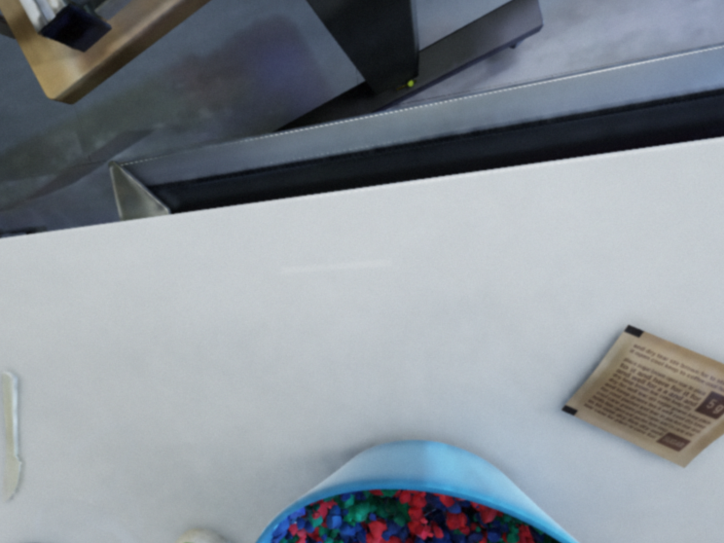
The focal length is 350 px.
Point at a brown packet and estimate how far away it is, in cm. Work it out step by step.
Pixel: (658, 392)
Opposite edges: (647, 450), (694, 351)
Size in the image = sqrt((694 - 647)^2 + (450 - 351)^2) = 110 px
Real size: about 5.3 cm
Depth = focal length * real size / size in the image = 350 * 5.3 / 110 = 16.9 cm
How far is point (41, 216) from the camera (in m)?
1.288
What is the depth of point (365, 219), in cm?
17.4
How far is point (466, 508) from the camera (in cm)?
17.5
